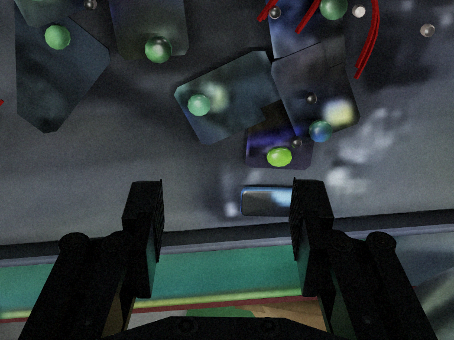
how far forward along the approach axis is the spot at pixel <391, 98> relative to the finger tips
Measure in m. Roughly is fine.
About 0.05 m.
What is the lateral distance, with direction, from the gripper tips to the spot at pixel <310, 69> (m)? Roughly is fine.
Right by 0.03 m.
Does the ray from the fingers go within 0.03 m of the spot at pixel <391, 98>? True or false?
False.
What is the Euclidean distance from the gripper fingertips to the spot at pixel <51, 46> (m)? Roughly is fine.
About 0.08 m.
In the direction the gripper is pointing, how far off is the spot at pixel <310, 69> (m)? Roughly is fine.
About 0.04 m.
